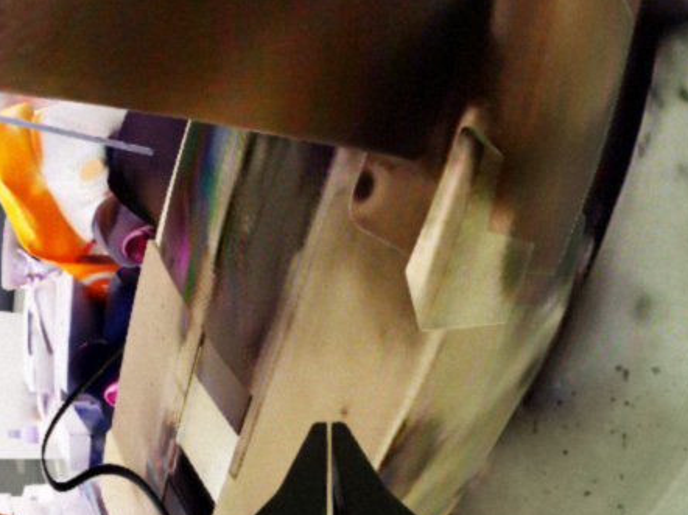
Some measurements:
The black looped cord: nearer than 18 inches to the end effector's fingertips? Return JSON. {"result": true}
How far does the camera sit from point (326, 112)? Use inches. Return JSON. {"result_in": 3.7}
What's the fingertip-to-target distance if the target is point (298, 346)? Use inches. Return JSON. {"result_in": 1.9}
pointing line of jaws within 1 inch of point (326, 112)
Return JSON. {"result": false}
